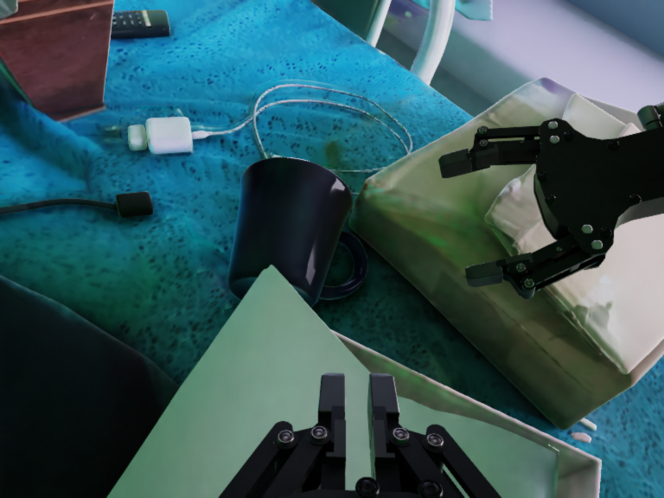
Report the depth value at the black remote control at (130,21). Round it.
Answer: Estimated at 60 cm.
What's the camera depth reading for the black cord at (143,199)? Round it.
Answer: Roughly 45 cm.
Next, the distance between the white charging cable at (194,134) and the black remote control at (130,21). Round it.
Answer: Looks like 21 cm.
